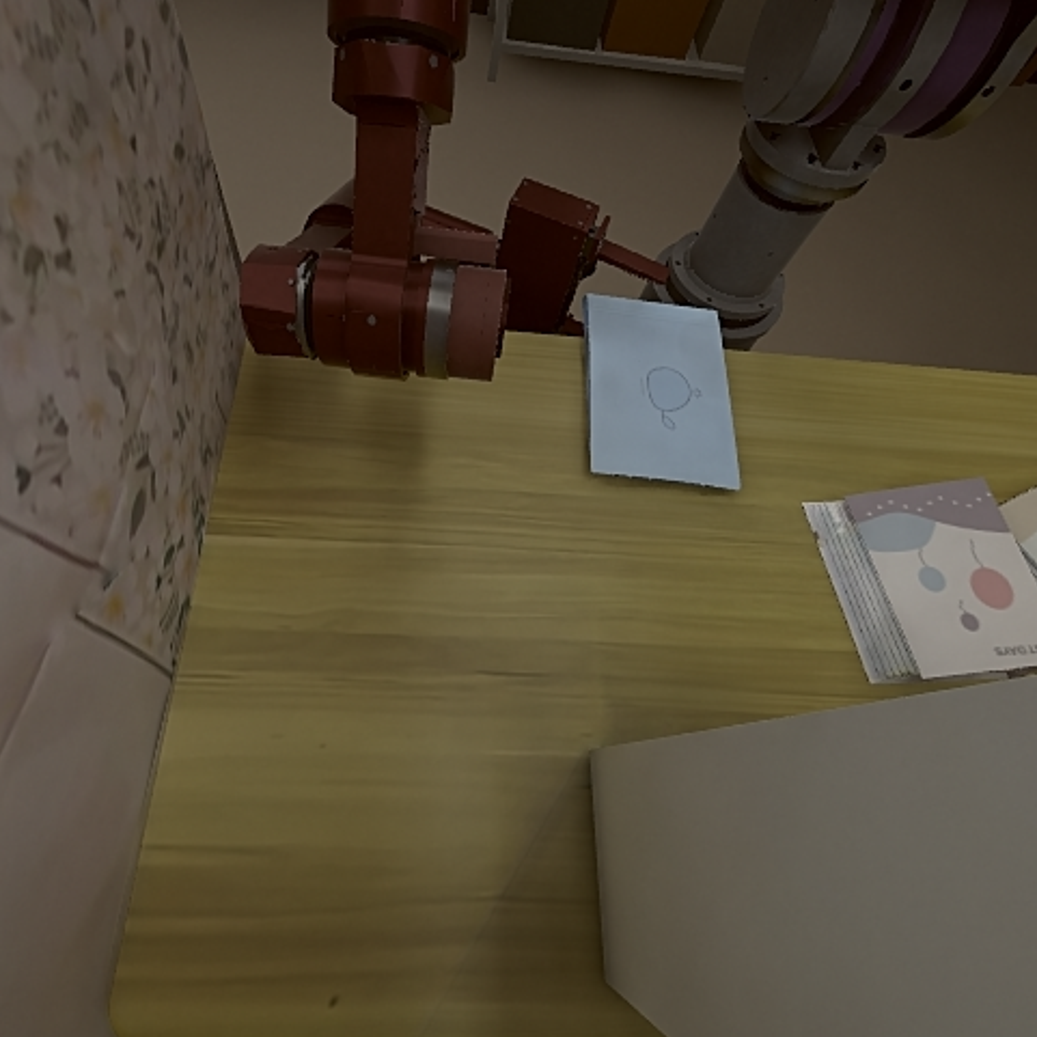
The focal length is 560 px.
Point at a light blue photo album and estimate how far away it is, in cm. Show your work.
Pixel: (641, 417)
Endpoints: (586, 395), (728, 387)
Span in pixels = √((728 − 586)² + (395 − 387)²) = 142 px
True span ≈ 15.0 cm
Depth = focal length × true span / span in pixels = 560 × 15.0 / 142 = 59.2 cm
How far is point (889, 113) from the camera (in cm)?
44.4
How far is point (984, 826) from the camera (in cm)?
14.7
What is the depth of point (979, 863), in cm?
14.8
